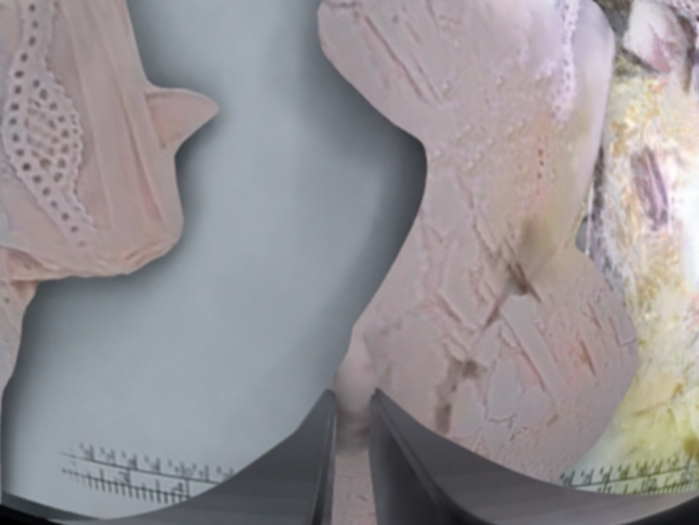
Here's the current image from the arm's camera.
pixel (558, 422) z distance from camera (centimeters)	16.4
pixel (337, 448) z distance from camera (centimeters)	11.6
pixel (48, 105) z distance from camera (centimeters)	12.3
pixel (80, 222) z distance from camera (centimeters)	13.9
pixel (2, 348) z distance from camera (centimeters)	14.9
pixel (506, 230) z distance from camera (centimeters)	14.8
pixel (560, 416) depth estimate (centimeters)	16.4
